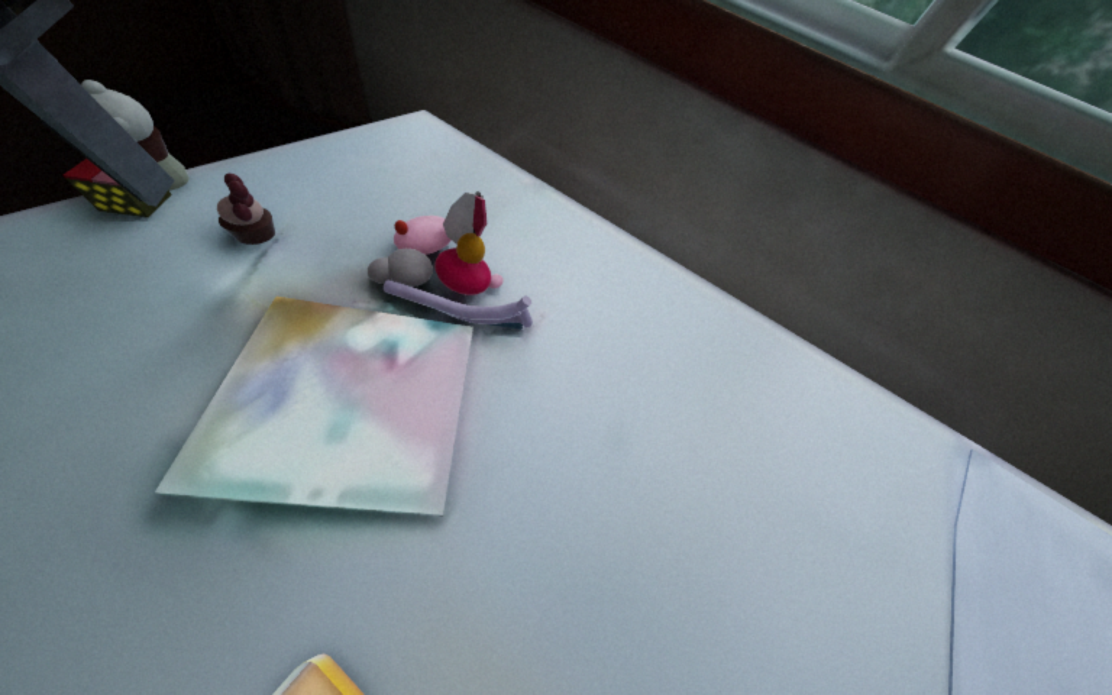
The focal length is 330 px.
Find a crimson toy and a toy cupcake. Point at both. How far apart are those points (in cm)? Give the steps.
Crimson toy: at (471, 275), depth ≈ 25.4 cm
Toy cupcake: at (241, 210), depth ≈ 23.1 cm
Offset in the image plane ≈ 15.9 cm
Depth offset = 25.4 − 23.1 = 2.3 cm
Straight-line distance = √(offset in the image plane² + depth offset²) = √(15.9² + 2.3²) = 16.1 cm
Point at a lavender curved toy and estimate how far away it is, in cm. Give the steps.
Position in the image: (479, 314)
Edge pixels: (405, 299), (529, 313)
Size in the image = √((529 − 405)² + (313 − 299)²) = 125 px
Actual size ≈ 9.3 cm
Distance = focal length × actual size ÷ size in the image = 330 × 9.3 ÷ 125 = 24.6 cm
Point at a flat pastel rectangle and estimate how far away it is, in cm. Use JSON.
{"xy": [335, 435], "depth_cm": 18.7}
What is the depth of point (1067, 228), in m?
0.621
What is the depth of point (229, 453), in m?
0.171
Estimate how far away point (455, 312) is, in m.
0.243
